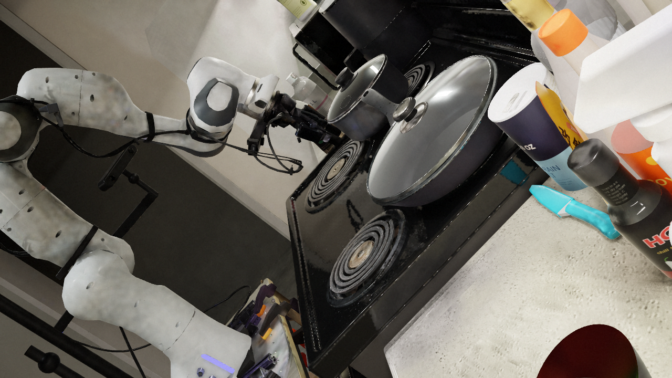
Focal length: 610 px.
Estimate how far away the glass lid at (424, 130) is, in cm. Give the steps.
Physical span ≈ 26.4 cm
Edge pixels: (370, 196), (486, 57)
Span in the image = √((486 − 370)² + (196 − 57)²) = 181 px
Distance from the camera = focal length × physical span / span in the image = 610 × 26.4 / 181 = 89.0 cm
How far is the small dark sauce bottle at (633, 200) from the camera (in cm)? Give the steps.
Physical span ≈ 5.2 cm
Edge pixels: (612, 224), (652, 181)
Span in the image = √((652 − 612)² + (224 − 181)²) = 59 px
Distance from the camera = focal length × physical span / span in the image = 610 × 5.2 / 59 = 53.8 cm
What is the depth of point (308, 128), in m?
1.323
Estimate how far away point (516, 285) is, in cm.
71.7
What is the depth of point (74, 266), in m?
1.154
